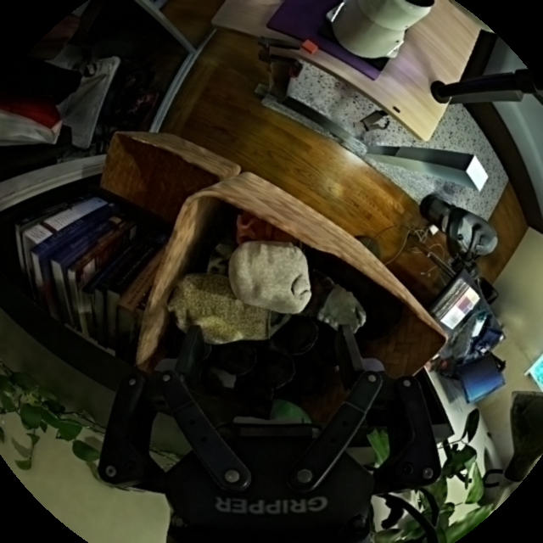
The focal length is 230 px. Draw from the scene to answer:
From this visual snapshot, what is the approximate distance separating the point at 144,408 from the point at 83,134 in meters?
1.668

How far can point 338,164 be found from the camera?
4.471 feet

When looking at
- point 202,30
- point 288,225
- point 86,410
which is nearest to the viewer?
point 288,225

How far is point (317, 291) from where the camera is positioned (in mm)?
271

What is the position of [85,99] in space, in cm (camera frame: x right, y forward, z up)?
(-114.4, 74.7, 105.5)

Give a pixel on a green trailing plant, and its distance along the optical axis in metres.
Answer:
[74, 426], 0.222 metres

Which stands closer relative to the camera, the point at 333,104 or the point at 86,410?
the point at 86,410

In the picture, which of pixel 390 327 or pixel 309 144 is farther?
pixel 309 144

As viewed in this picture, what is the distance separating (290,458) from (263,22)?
69.1 centimetres

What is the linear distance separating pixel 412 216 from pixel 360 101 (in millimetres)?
969

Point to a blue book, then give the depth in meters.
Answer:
(104, 213), 0.381 meters

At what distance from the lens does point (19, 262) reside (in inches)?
9.67

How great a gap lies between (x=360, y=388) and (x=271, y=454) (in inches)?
1.96

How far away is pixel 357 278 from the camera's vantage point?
0.915 ft

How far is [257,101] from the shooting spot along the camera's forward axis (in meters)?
1.155

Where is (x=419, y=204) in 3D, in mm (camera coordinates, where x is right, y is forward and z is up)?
(1178, 1474, 530)

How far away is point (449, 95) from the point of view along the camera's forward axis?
30.8 centimetres

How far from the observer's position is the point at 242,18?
0.284 metres

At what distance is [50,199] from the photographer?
287mm
